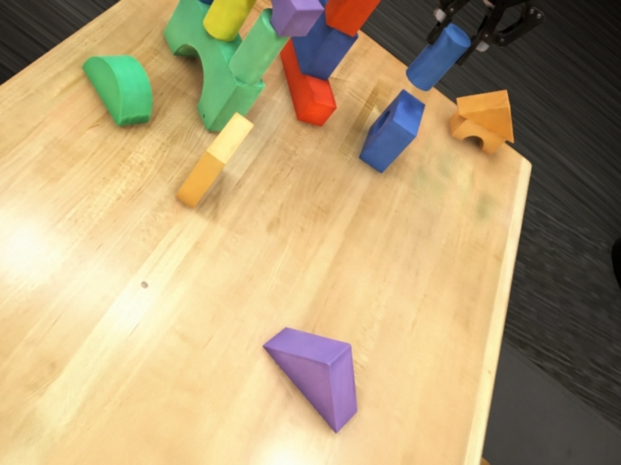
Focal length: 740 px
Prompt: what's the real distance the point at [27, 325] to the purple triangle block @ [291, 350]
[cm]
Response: 22.5

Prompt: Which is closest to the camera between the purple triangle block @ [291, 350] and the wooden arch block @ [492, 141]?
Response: purple triangle block

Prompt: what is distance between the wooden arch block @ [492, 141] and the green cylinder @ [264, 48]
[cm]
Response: 48.2

